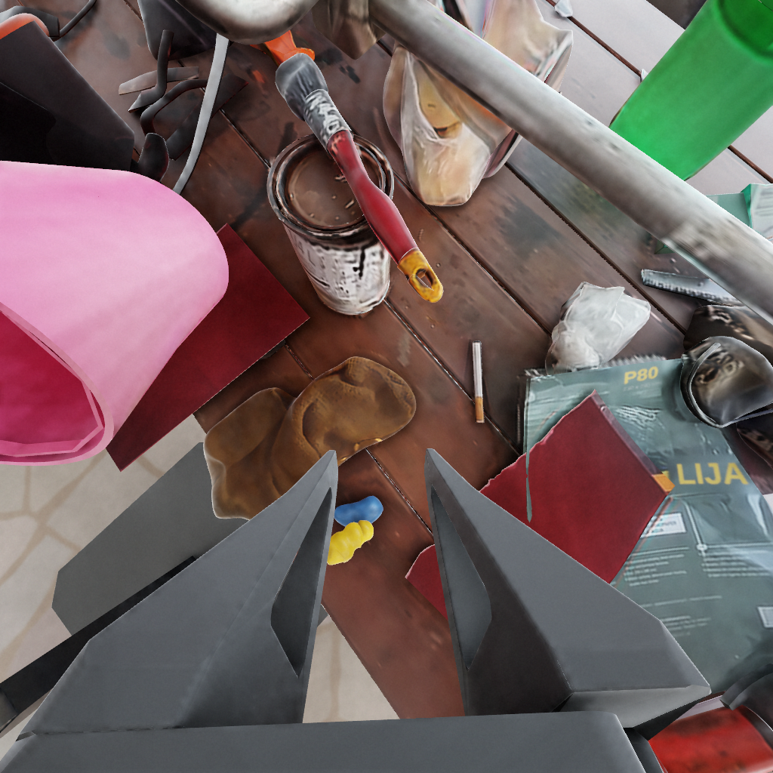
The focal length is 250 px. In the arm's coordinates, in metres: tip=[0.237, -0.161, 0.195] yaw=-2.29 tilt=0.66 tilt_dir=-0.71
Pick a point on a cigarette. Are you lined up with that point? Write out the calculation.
Cigarette: at (475, 353)
Where the gripper would land if lowered straight down: (382, 443)
Gap right in the image ≈ 0.093 m
Gap up in the image ≈ 0.085 m
Image right, in the arm's axes = (cos(yaw), sin(yaw)) = (cos(-2.29), sin(-2.29)) = (-0.659, -0.752)
Image up, in the arm's axes = (-sin(yaw), cos(yaw)) = (0.752, -0.659)
Move = gap right · image right + gap up · image up = 0.093 · (-0.659, -0.752) + 0.085 · (0.752, -0.659) = (0.003, -0.126) m
Goal = tip + move = (0.237, -0.161) + (0.003, -0.126) = (0.240, -0.287) m
Length of the move = √(0.003² + (-0.126)²) = 0.126 m
Lined up (within 0.02 m)? 0.126 ≥ 0.02, so no
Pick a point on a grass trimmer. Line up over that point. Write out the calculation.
Grass trimmer: at (700, 246)
Where the gripper would land if lowered straight down: (382, 443)
Gap right in the image ≈ 0.188 m
Gap up in the image ≈ 0.114 m
Image right, in the arm's axes = (cos(yaw), sin(yaw)) = (cos(-2.29), sin(-2.29)) = (-0.659, -0.752)
Image up, in the arm's axes = (-sin(yaw), cos(yaw)) = (0.752, -0.659)
Move = gap right · image right + gap up · image up = 0.188 · (-0.659, -0.752) + 0.114 · (0.752, -0.659) = (-0.038, -0.217) m
Goal = tip + move = (0.237, -0.161) + (-0.038, -0.217) = (0.199, -0.378) m
Length of the move = √((-0.038)² + (-0.217)²) = 0.220 m
Already lined up (within 0.02 m)? 0.220 ≥ 0.02, so no
